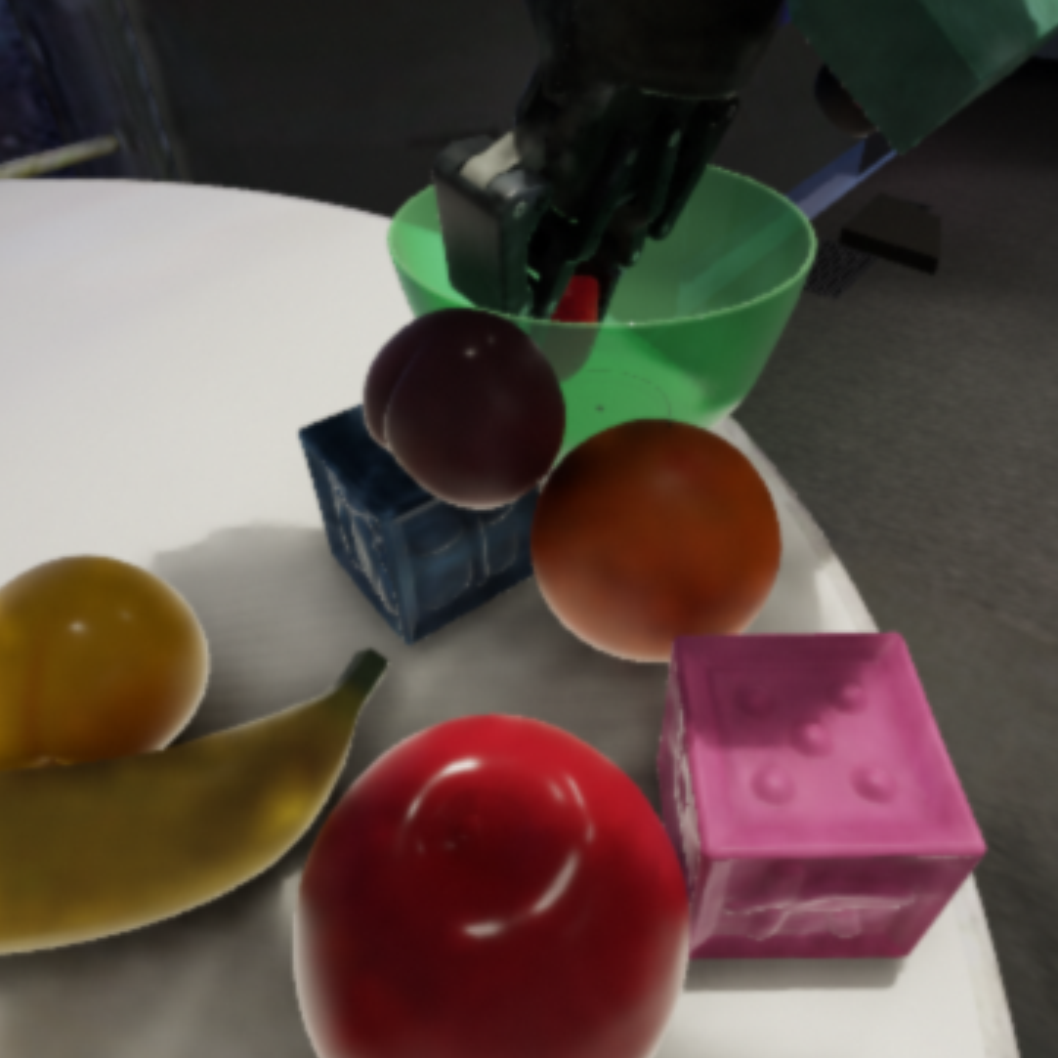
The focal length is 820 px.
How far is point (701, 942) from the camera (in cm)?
18.4
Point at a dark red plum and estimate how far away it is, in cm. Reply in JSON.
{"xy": [429, 382], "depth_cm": 19.3}
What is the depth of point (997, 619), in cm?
167.3
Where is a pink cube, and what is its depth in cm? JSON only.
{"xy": [845, 851], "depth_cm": 15.2}
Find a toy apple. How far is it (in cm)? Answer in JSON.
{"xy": [523, 977], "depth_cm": 12.3}
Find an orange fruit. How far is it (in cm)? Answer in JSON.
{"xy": [637, 567], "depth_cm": 20.6}
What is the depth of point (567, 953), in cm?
12.5
